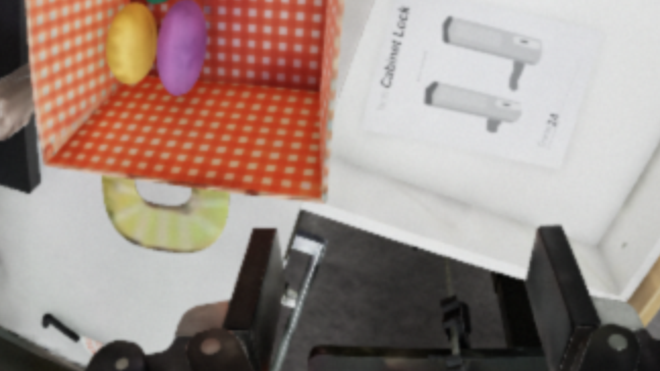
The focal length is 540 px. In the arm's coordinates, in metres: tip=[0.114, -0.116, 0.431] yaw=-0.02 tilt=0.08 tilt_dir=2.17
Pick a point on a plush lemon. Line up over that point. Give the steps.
Plush lemon: at (131, 66)
Spot straight below the gripper: (410, 3)
Error right in the picture ≈ -0.176 m
Error up in the picture ≈ 0.001 m
Picture right, in the arm's axes = (cos(yaw), sin(yaw)) = (cos(-0.02), sin(-0.02)) = (1.000, -0.020)
Picture up, in the arm's axes = (-sin(yaw), cos(yaw)) = (0.020, 1.000)
Move = error right × picture right + error up × picture up = -0.176 × (1.000, -0.020) + 0.001 × (0.020, 1.000) = (-0.176, 0.005) m
New position = tip + move = (0.114, -0.116) + (-0.176, 0.005) = (-0.062, -0.111) m
Length of the move = √((-0.176)² + 0.005²) = 0.176 m
Lined up to begin with (within 0.02 m)? 0.176 ≥ 0.02, so no
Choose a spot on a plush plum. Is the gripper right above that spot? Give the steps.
Plush plum: at (172, 56)
Spot straight below the gripper: (410, 3)
Error right in the picture ≈ -0.142 m
Error up in the picture ≈ 0.009 m (measured parallel to the ground, though from here the point appears below the landing spot)
Picture right, in the arm's axes = (cos(yaw), sin(yaw)) = (cos(-0.02), sin(-0.02)) = (1.000, -0.020)
Picture up, in the arm's axes = (-sin(yaw), cos(yaw)) = (0.020, 1.000)
Move = error right × picture right + error up × picture up = -0.142 × (1.000, -0.020) + 0.009 × (0.020, 1.000) = (-0.142, 0.012) m
New position = tip + move = (0.114, -0.116) + (-0.142, 0.012) = (-0.028, -0.104) m
Length of the move = √((-0.142)² + 0.012²) = 0.143 m
Lined up (within 0.02 m)? 0.143 ≥ 0.02, so no
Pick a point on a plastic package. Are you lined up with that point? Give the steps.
Plastic package: at (15, 109)
Spot straight below the gripper: (410, 3)
Error right in the picture ≈ -0.249 m
Error up in the picture ≈ -0.011 m
Picture right, in the arm's axes = (cos(yaw), sin(yaw)) = (cos(-0.02), sin(-0.02)) = (1.000, -0.020)
Picture up, in the arm's axes = (-sin(yaw), cos(yaw)) = (0.020, 1.000)
Move = error right × picture right + error up × picture up = -0.249 × (1.000, -0.020) + (-0.011) × (0.020, 1.000) = (-0.249, -0.006) m
New position = tip + move = (0.114, -0.116) + (-0.249, -0.006) = (-0.135, -0.122) m
Length of the move = √((-0.249)² + (-0.006)²) = 0.249 m
Lined up (within 0.02 m)? 0.249 ≥ 0.02, so no
